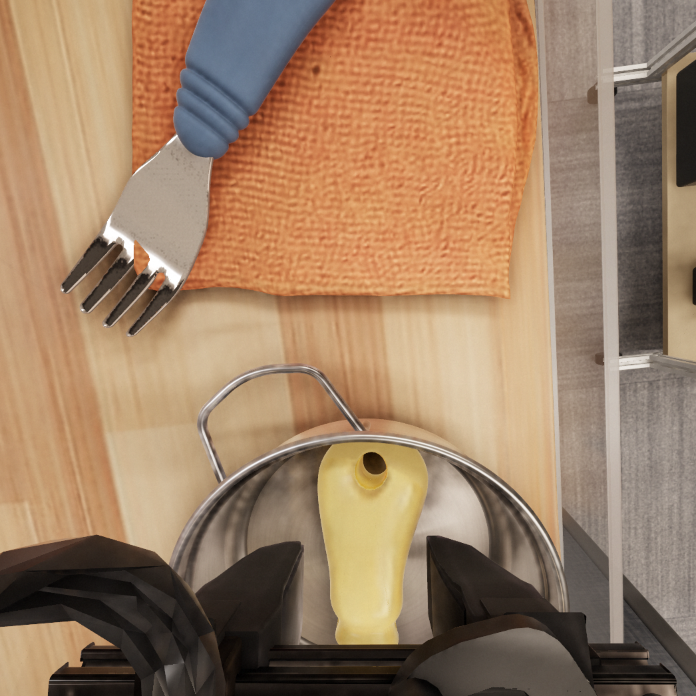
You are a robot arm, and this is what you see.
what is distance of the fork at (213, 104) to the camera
about 9.1 centimetres
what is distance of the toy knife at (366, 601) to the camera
about 9.4 centimetres
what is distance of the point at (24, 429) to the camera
about 12.5 centimetres
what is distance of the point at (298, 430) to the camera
about 11.9 centimetres
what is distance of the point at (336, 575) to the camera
about 9.8 centimetres
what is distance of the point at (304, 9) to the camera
about 8.6 centimetres
